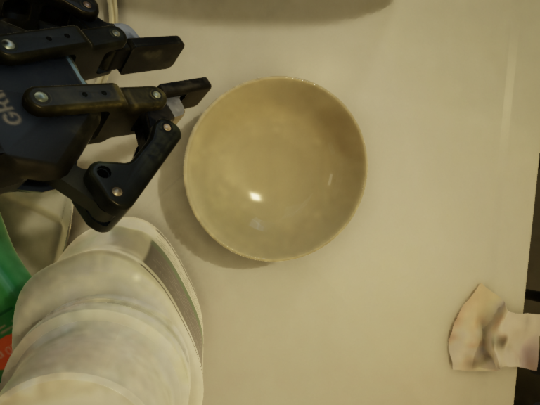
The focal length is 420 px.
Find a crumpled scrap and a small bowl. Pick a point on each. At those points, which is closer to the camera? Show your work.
Crumpled scrap: pixel (481, 324), depth: about 41.3 cm
Small bowl: pixel (261, 150), depth: about 35.9 cm
Compare the depths: 35.9 < 41.3
Answer: small bowl
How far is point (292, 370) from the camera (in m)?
0.385
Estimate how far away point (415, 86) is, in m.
0.385
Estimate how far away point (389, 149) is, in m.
0.385
